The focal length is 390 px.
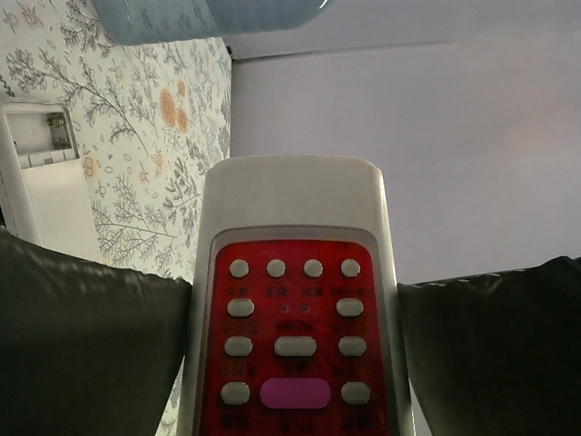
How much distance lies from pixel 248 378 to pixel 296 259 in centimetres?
3.1

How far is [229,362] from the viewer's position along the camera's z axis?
9.1cm

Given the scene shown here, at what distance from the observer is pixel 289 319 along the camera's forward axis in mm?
96

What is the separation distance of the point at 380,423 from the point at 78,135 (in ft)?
0.879

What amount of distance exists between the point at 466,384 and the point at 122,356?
0.196ft

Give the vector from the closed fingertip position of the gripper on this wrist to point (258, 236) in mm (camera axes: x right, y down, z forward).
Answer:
(-9, -10, 0)

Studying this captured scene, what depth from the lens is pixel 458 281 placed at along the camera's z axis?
2.77 inches

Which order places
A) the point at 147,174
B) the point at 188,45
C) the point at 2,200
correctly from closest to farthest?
the point at 2,200, the point at 147,174, the point at 188,45

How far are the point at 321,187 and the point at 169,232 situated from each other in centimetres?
32.8

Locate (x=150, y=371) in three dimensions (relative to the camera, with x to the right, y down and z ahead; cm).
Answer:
(-2.8, 3.1, 7.8)

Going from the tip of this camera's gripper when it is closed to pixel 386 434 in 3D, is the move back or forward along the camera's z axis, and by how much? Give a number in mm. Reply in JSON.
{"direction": "back", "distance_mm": 21}

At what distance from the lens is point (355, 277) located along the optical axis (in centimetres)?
10.0

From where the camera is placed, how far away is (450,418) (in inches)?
2.93

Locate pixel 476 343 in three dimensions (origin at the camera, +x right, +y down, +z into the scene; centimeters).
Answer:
(3.1, 2.1, 6.4)

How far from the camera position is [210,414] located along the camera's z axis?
86 mm

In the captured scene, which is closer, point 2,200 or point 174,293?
point 174,293

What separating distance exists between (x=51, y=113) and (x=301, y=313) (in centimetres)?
21.9

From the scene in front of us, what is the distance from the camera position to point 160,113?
402 mm

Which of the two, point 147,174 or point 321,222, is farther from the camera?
point 147,174

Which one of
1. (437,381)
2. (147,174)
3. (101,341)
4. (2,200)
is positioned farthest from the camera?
(147,174)

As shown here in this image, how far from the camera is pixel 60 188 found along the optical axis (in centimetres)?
22.2

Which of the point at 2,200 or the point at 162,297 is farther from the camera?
the point at 2,200

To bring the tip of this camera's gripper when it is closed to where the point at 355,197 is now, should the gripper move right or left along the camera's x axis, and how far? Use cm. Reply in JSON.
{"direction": "right", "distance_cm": 1.8}

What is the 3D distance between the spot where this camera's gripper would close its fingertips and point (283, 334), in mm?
17

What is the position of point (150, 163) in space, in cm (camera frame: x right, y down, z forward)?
(-13.5, -5.2, 37.3)

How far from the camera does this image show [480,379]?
0.064m

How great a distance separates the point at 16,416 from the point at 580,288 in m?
0.064
